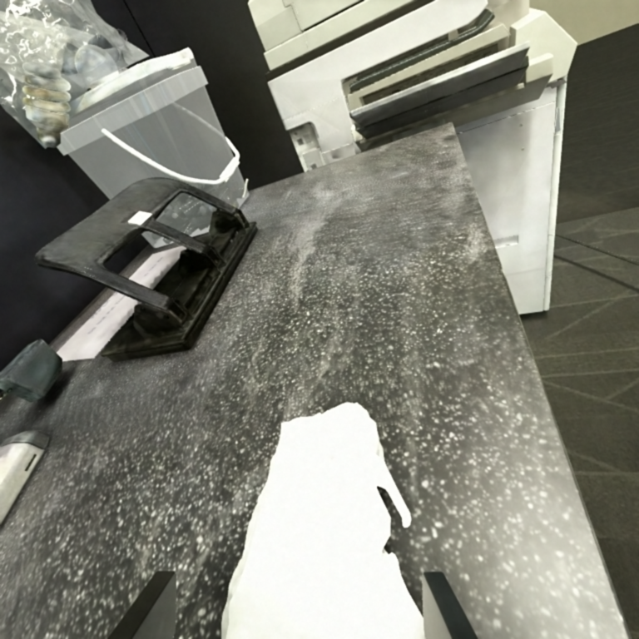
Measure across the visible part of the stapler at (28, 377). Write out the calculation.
Real size ≈ 4.9 cm
Opposite edges: (12, 361), (45, 395)
Size in pixels = √((45 − 12)² + (395 − 361)²) = 47 px
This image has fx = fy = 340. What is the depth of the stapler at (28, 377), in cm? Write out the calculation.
Distance from the camera = focal length × real size ÷ size in pixels = 340 × 4.9 ÷ 47 = 35.4 cm
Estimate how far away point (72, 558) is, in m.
0.230
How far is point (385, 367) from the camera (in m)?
0.250
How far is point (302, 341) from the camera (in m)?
0.306
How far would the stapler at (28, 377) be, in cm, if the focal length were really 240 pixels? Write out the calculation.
Distance from the camera = focal length × real size ÷ size in pixels = 240 × 4.9 ÷ 47 = 25.0 cm
